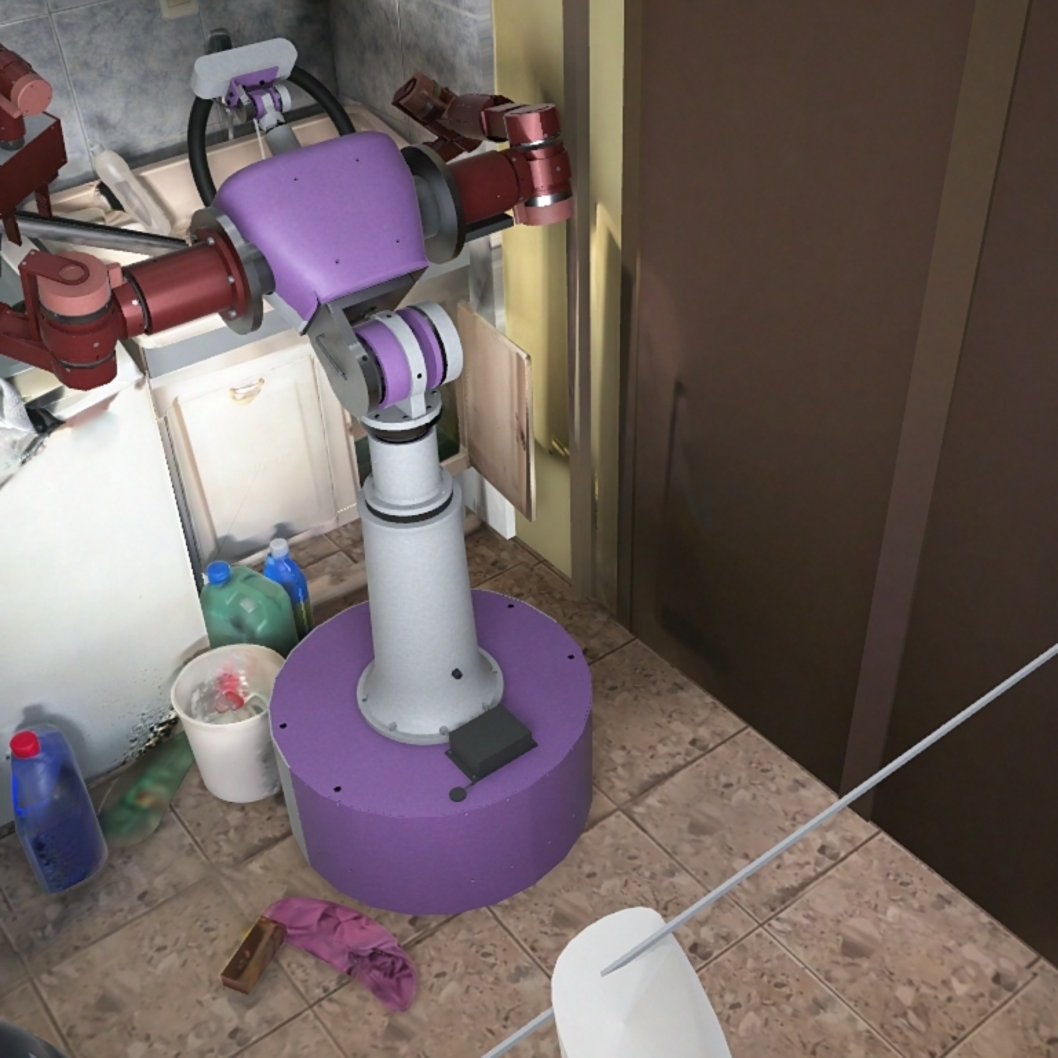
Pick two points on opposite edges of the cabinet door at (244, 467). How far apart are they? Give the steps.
Real size ~ 31.7 cm
Edge pixels: (180, 483), (327, 448)
Apparent size = sqrt((327 - 180)**2 + (483 - 448)**2) = 151 px
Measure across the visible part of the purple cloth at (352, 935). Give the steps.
Real size ~ 10.3 cm
Edge pixels: (333, 965), (365, 915)
Apparent size = sqrt((365 - 333)**2 + (965 - 915)**2) = 59 px
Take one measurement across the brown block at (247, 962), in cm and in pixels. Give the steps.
Real size ~ 12.8 cm
Edge pixels: (231, 988), (276, 921)
Apparent size = sqrt((276 - 231)**2 + (988 - 921)**2) = 81 px
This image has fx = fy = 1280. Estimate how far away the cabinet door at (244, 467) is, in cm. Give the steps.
Distance = focal length * real size / apparent size = 1280 * 31.7 / 151 = 268.7 cm
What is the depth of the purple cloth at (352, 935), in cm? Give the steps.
Distance = focal length * real size / apparent size = 1280 * 10.3 / 59 = 223.5 cm
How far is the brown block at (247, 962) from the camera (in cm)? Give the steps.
Distance = focal length * real size / apparent size = 1280 * 12.8 / 81 = 202.3 cm
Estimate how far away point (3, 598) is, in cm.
212.7
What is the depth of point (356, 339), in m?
1.74
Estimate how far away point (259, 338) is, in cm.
240.7
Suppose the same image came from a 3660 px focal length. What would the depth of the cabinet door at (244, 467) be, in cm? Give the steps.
Distance = focal length * real size / apparent size = 3660 * 31.7 / 151 = 768.4 cm
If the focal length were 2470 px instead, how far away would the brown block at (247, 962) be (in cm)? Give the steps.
Distance = focal length * real size / apparent size = 2470 * 12.8 / 81 = 390.3 cm
